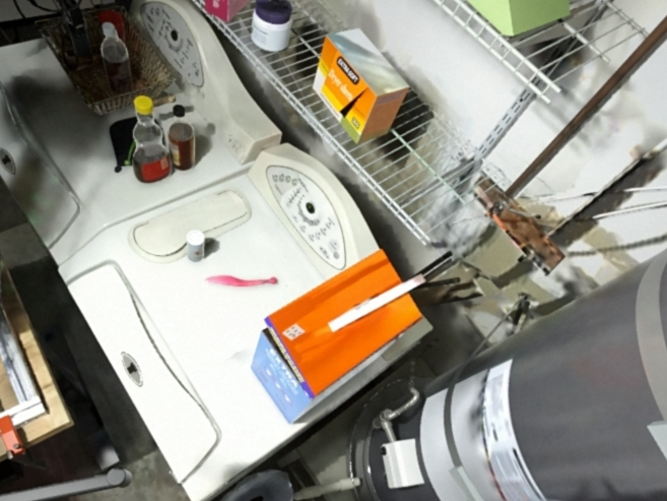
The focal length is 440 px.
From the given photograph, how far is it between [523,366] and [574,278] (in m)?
0.43

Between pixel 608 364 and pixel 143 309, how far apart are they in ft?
3.08

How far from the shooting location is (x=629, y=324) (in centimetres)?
59.3

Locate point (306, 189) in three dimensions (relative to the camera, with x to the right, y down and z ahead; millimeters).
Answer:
(-75, -154, 1182)

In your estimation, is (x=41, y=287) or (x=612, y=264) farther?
(x=41, y=287)

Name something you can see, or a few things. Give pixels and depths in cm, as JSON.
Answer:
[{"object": "detergent box", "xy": [368, 293], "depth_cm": 85.9}, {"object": "dryer door", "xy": [36, 200], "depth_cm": 115.4}, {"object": "dryer sheet box", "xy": [346, 66], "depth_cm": 95.8}, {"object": "washer door", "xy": [147, 385], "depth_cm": 97.7}]

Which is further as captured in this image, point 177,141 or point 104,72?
point 104,72

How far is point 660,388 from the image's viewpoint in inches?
20.52

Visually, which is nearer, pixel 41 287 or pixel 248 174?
pixel 248 174

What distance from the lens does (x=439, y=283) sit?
1.25 metres

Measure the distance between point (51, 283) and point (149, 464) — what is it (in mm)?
907

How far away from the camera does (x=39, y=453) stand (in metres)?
1.54

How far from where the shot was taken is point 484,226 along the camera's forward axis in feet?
4.06

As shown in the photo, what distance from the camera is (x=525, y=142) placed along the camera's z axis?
1051 mm

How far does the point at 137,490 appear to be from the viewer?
5.124 ft

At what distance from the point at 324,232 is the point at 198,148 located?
18.41 inches

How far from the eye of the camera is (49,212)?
1.14 meters

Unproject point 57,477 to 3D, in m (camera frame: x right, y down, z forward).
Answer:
(-1.029, 0.842, 1.517)
